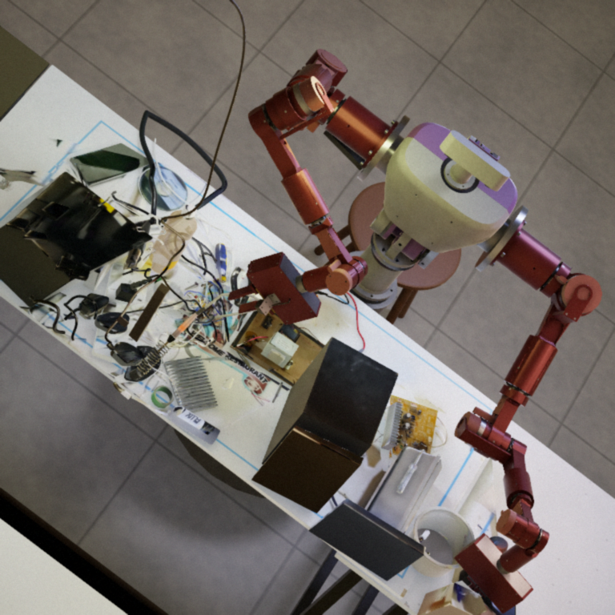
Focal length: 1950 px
| the dark rectangular panel at (391, 550) depth (from camera) | 4.20 m |
| depth to the grey finned heat sink at (197, 387) | 4.33 m |
| the surface at (436, 204) camera distance | 4.24 m |
